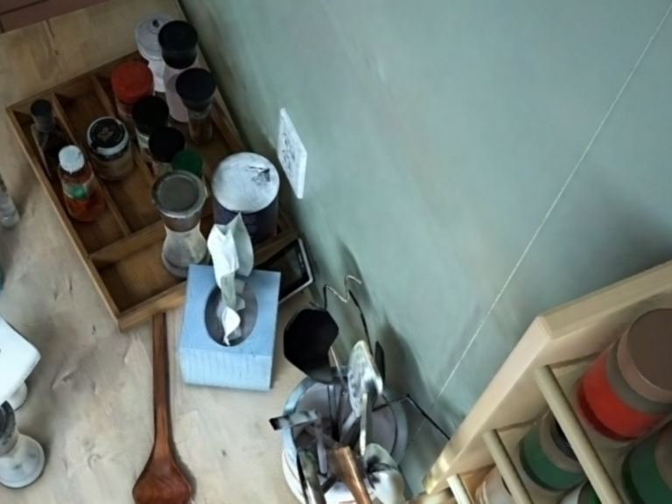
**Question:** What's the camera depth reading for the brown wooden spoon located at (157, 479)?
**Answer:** around 1.29 m

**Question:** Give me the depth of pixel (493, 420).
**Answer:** around 0.63 m

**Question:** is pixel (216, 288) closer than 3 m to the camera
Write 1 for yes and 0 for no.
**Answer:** 1

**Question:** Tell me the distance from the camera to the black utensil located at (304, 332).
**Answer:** around 1.13 m

